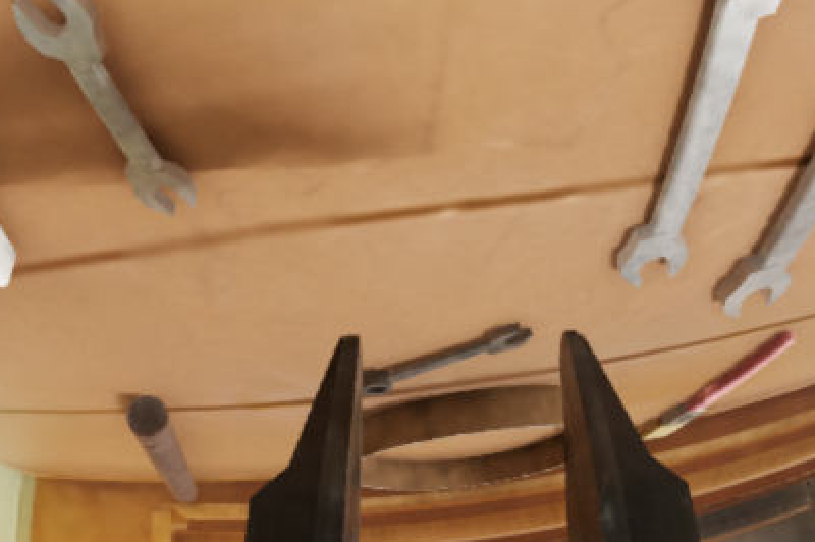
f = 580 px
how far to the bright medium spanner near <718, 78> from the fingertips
7.9 cm
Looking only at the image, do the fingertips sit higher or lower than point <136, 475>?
higher
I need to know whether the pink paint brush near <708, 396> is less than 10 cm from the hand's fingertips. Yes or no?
no
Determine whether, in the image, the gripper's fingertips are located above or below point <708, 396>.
above
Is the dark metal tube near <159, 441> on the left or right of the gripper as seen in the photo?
left
